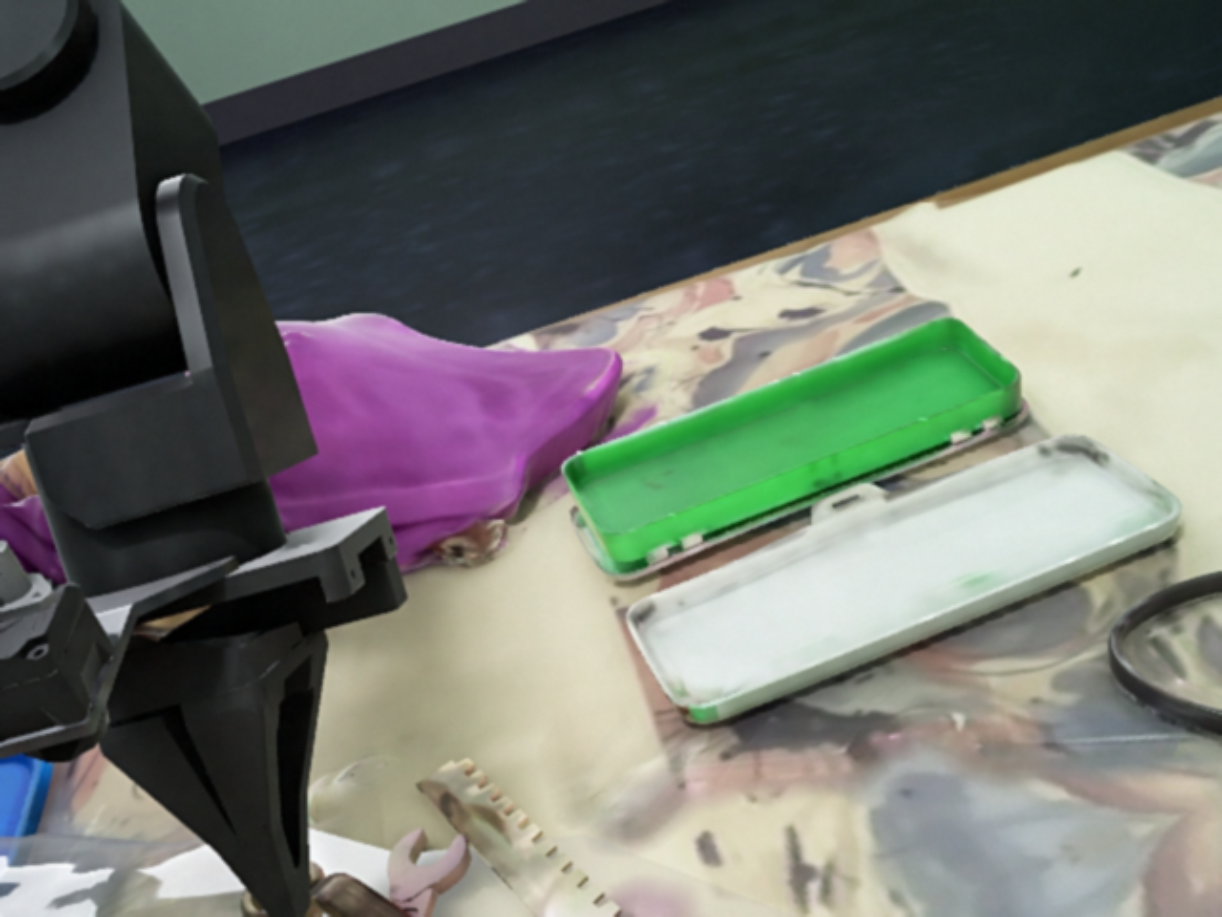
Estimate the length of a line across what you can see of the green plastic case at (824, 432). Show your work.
Real span ≈ 21.0 cm
Opposite edges: (574, 527), (1011, 363)
Span in pixels = √((1011 − 574)² + (527 − 363)²) = 467 px
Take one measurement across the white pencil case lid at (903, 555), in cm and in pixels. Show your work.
Real span ≈ 21.1 cm
Opposite edges: (645, 661), (1130, 464)
Span in pixels = √((1130 − 645)² + (661 − 464)²) = 523 px
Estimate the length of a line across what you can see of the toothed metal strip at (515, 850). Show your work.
Real span ≈ 2.1 cm
Opposite edges: (494, 872), (538, 829)
Span in pixels = √((538 − 494)² + (872 − 829)²) = 62 px
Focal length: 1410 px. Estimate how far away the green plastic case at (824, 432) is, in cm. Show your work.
Distance = focal length × real span ÷ span in pixels = 1410 × 21.0 ÷ 467 = 63.4 cm
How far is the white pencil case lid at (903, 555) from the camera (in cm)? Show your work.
Distance = focal length × real span ÷ span in pixels = 1410 × 21.1 ÷ 523 = 56.9 cm
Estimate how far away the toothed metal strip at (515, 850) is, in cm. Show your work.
Distance = focal length × real span ÷ span in pixels = 1410 × 2.1 ÷ 62 = 47.8 cm
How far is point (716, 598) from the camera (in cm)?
57.1
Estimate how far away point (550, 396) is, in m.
0.693
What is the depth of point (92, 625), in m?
0.295
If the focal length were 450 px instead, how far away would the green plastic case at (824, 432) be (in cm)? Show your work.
Distance = focal length × real span ÷ span in pixels = 450 × 21.0 ÷ 467 = 20.2 cm
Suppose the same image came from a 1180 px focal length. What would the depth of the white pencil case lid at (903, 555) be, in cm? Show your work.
Distance = focal length × real span ÷ span in pixels = 1180 × 21.1 ÷ 523 = 47.6 cm
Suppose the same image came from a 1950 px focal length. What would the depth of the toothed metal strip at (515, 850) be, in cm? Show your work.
Distance = focal length × real span ÷ span in pixels = 1950 × 2.1 ÷ 62 = 66.0 cm
